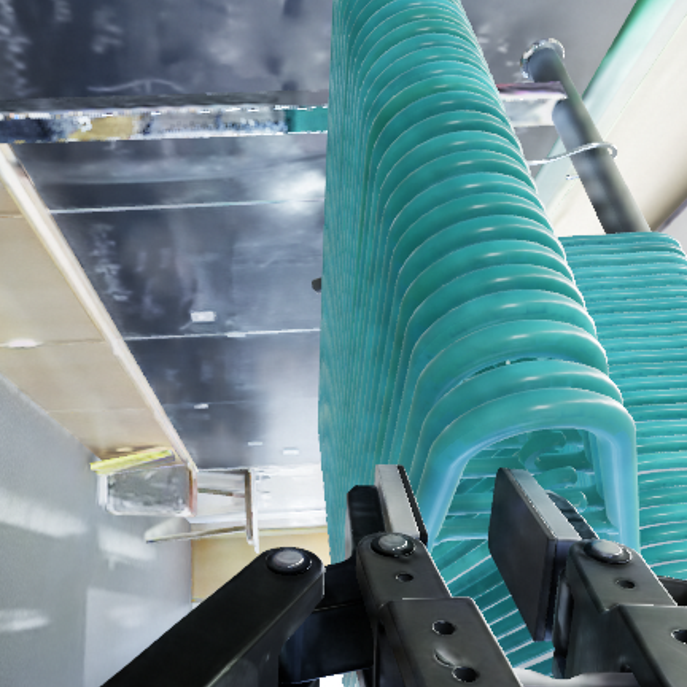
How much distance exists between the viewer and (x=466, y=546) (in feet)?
1.437

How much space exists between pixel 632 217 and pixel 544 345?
0.376 metres

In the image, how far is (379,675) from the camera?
0.100m

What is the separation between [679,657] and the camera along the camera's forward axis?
8.6 cm

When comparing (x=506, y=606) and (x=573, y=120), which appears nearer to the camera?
(x=506, y=606)

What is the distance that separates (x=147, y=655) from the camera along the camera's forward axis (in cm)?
8.6

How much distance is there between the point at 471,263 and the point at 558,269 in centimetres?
2.3

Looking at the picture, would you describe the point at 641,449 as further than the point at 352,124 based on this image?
Yes

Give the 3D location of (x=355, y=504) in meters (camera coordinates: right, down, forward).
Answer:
(0.002, 0.035, 0.147)

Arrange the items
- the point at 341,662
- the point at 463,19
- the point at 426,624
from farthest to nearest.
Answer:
the point at 463,19
the point at 341,662
the point at 426,624

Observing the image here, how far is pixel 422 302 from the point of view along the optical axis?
0.577 ft

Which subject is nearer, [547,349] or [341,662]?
[341,662]

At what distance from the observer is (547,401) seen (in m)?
0.144

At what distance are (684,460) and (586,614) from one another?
271 mm

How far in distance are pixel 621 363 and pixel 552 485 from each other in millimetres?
224

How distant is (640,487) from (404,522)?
0.250 meters

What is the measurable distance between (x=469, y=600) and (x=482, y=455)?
35.7 centimetres

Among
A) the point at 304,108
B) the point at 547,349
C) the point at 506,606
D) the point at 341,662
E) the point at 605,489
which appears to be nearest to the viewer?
the point at 341,662

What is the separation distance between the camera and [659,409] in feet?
1.205

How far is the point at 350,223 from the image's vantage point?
0.290 m

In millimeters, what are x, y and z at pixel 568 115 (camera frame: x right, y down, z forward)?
(172, -175, 571)

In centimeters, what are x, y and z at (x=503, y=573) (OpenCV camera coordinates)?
(3.5, 5.1, 15.4)

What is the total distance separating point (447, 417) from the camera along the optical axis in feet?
0.509
